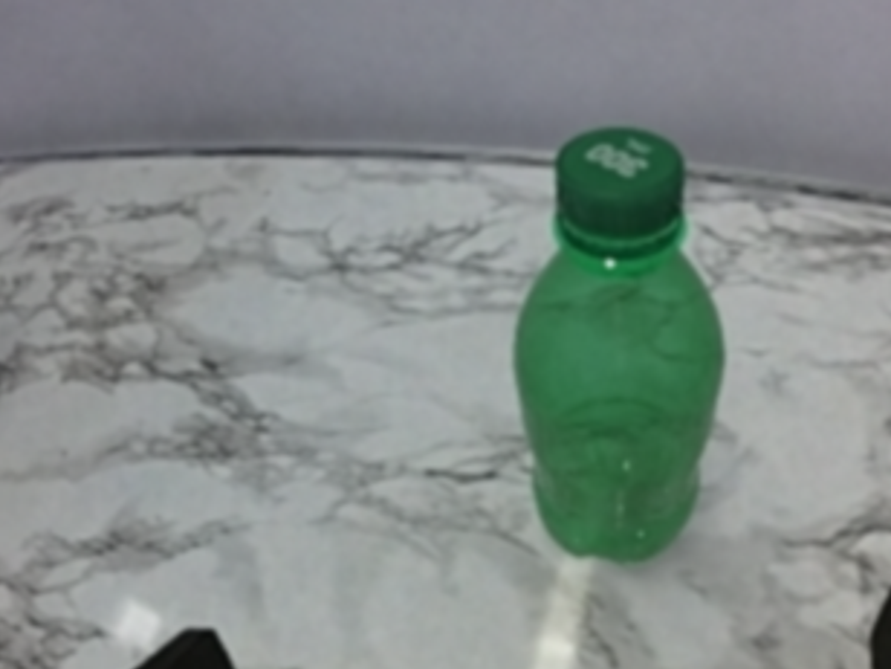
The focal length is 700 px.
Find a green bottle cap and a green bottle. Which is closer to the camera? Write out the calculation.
Green bottle cap: at (643, 189), depth: about 14.4 cm
Green bottle: at (626, 354), depth: about 16.9 cm
Depths: 14.4 < 16.9
Closer: green bottle cap
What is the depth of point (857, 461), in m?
0.274
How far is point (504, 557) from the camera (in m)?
0.265
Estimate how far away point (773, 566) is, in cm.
24.9
